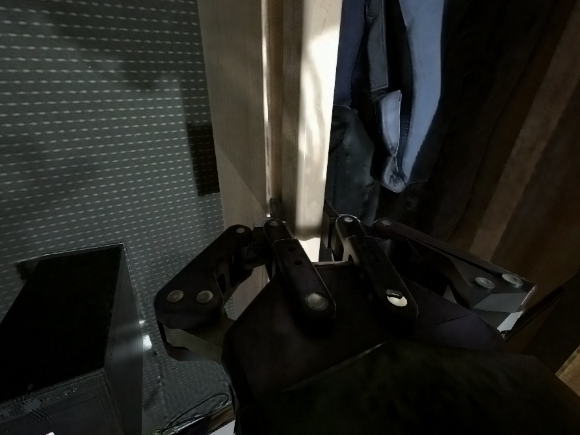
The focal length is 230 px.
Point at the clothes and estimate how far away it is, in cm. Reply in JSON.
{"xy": [402, 69], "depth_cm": 22.2}
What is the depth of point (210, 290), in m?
0.082
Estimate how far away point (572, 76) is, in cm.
17.1
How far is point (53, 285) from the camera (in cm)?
64.5
